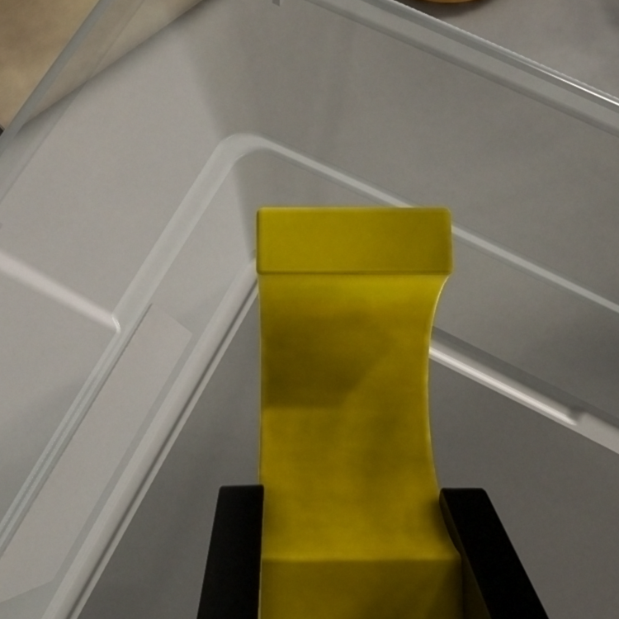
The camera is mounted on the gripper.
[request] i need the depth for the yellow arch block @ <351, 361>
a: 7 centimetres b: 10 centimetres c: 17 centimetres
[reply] b: 10 centimetres
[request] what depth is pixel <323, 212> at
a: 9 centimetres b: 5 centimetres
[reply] a: 9 centimetres
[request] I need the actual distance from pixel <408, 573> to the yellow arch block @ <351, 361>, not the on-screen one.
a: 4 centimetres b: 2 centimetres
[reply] a: 4 centimetres
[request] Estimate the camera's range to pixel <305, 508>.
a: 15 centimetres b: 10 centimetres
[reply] b: 10 centimetres
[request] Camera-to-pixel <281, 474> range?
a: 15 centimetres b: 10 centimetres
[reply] b: 10 centimetres
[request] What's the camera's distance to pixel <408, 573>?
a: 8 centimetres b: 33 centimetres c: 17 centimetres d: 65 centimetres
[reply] a: 8 centimetres
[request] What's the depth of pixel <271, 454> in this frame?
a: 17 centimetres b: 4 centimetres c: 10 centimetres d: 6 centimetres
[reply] c: 10 centimetres
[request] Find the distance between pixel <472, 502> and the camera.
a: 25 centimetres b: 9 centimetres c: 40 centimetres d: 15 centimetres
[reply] b: 9 centimetres
